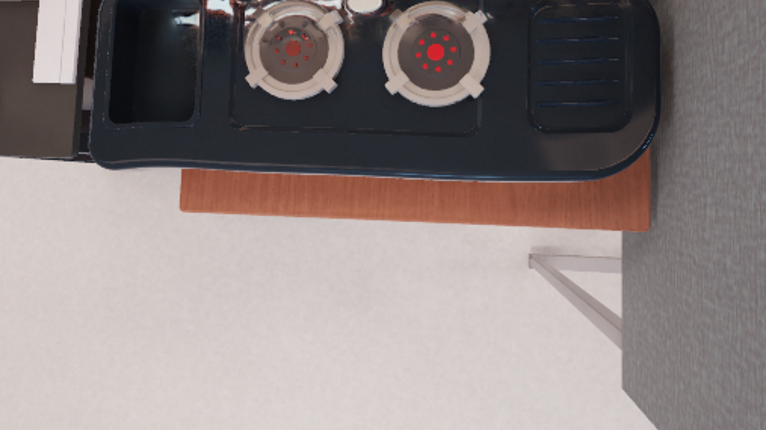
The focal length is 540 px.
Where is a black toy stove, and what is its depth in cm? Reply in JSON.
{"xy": [520, 46], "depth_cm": 40.9}
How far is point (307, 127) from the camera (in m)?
0.428
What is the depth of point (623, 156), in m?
0.393
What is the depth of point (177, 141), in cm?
43.6
